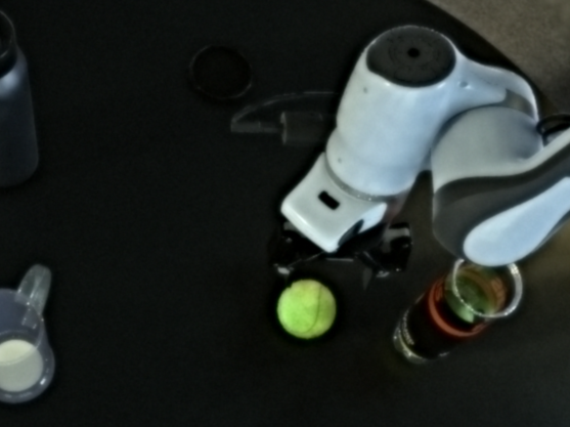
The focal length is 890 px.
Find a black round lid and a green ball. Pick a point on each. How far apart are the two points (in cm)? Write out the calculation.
Black round lid: at (216, 63), depth: about 116.8 cm
Green ball: at (306, 297), depth: about 103.3 cm
Offset across the image: about 33.2 cm
Depth offset = 116.8 - 103.3 = 13.5 cm
Distance = sqrt(offset across the image^2 + depth offset^2) = sqrt(33.2^2 + 13.5^2) = 35.8 cm
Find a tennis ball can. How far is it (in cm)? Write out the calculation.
Location: (438, 306)
Edges: (437, 280), (473, 335)
Apparent size = sqrt((473 - 437)^2 + (335 - 280)^2) = 66 px
Real size: about 7.1 cm
Depth = focal length * real size / apparent size = 890 * 7.1 / 66 = 95.7 cm
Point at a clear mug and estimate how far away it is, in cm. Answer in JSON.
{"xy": [17, 327], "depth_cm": 98.4}
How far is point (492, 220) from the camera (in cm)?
71.1
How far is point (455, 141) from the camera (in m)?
0.746
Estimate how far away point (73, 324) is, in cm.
103.6
